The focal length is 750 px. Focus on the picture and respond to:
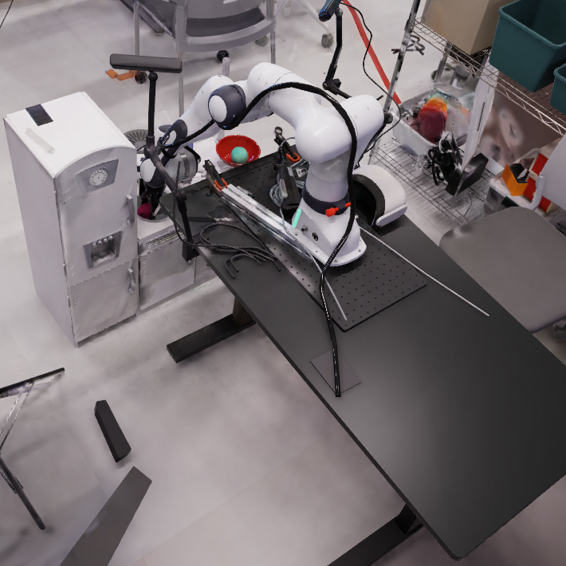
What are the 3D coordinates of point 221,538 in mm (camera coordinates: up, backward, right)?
(-773, -2284, -187)

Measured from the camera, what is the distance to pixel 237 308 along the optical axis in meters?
2.641

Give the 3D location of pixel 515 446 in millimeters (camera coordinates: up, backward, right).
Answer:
(-383, -1767, 543)

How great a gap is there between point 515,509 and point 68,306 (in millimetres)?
1516

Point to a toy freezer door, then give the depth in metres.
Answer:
[102, 290], 2.492 metres

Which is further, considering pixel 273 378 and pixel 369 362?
pixel 273 378

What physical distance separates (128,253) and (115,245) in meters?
0.082

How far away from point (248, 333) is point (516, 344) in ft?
3.609

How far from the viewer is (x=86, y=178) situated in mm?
2079

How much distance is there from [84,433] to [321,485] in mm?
787

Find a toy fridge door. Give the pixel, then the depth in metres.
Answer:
(103, 193), 2.168 metres

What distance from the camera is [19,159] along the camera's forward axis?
2196 mm

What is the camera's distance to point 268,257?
2.028m

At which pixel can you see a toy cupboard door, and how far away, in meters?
[174, 272], 2.696 meters

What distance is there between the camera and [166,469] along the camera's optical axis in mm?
2399

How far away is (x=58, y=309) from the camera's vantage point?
8.499 ft

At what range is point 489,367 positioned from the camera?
190.2cm

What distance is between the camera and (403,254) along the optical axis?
83.08 inches

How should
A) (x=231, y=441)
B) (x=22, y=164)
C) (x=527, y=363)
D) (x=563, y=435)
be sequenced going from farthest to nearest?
(x=231, y=441) > (x=22, y=164) > (x=527, y=363) > (x=563, y=435)

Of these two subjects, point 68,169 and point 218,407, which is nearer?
point 68,169
